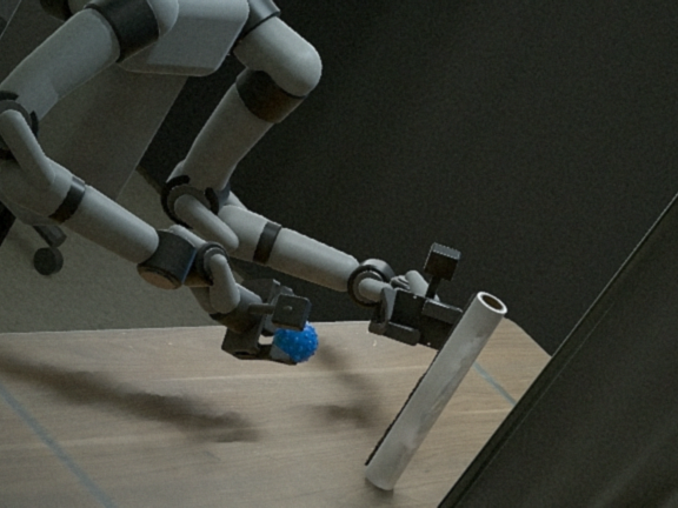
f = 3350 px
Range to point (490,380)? 5.05 meters
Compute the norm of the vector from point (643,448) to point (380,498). 0.67 meters
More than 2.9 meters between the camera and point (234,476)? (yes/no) yes
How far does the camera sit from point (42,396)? 4.28 meters
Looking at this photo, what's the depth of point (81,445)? 4.23 meters
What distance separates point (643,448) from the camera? 3.94 meters
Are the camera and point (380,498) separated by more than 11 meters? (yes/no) no
